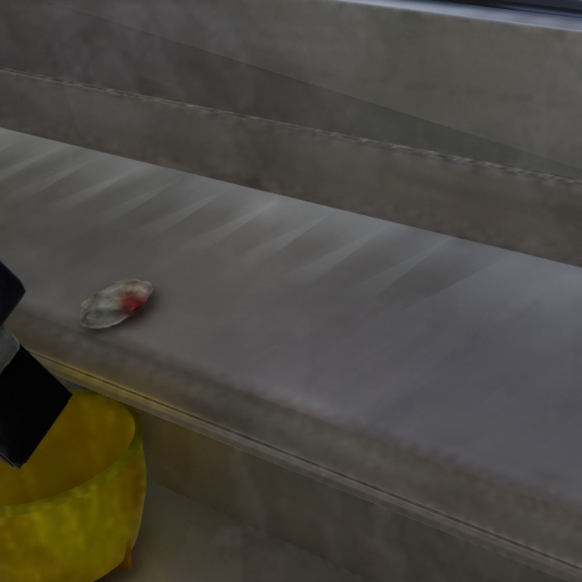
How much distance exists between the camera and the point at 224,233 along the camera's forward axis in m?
0.45

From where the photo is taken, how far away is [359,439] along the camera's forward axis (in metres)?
0.34

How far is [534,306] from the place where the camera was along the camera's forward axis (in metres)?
0.38

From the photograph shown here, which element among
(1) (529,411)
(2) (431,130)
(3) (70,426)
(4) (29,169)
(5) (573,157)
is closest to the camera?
(1) (529,411)

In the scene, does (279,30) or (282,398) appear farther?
(279,30)

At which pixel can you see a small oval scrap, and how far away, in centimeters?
(104, 307), 41.1 centimeters

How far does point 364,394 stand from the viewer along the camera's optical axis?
357 mm

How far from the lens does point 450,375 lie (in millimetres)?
357

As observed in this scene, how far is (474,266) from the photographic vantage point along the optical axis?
1.321ft

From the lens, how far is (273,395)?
0.36 m

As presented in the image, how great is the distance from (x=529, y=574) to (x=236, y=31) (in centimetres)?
17.2

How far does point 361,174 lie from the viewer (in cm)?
43.8

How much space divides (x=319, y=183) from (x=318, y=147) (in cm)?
1.1

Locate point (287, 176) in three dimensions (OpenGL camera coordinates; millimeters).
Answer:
(-1, 32, -461)

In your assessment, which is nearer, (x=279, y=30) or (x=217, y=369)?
(x=217, y=369)

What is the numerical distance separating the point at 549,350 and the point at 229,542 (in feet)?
0.41

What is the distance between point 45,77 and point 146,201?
0.08m

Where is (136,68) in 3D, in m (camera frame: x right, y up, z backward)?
(-0.046, 0.066, -0.497)
